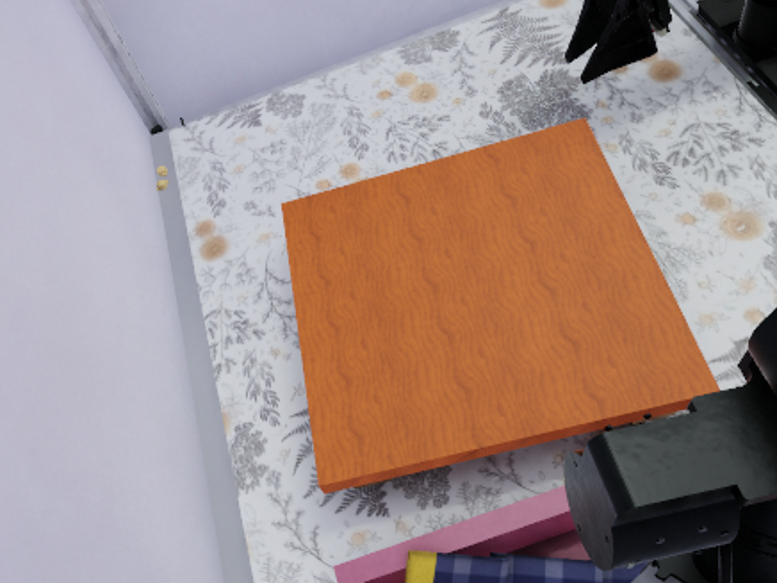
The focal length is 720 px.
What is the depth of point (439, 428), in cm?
65.0
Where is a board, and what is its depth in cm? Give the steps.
Position in the image: (400, 293)
Edges: (299, 343), (655, 260)
Size in pixels = sqrt((655 - 299)^2 + (343 - 260)^2) = 366 px
Physical size: about 35.6 cm
Distance from the camera = focal length * physical size / size in pixels = 720 * 35.6 / 366 = 70.0 cm
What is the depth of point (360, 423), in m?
0.671
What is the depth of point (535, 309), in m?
0.691
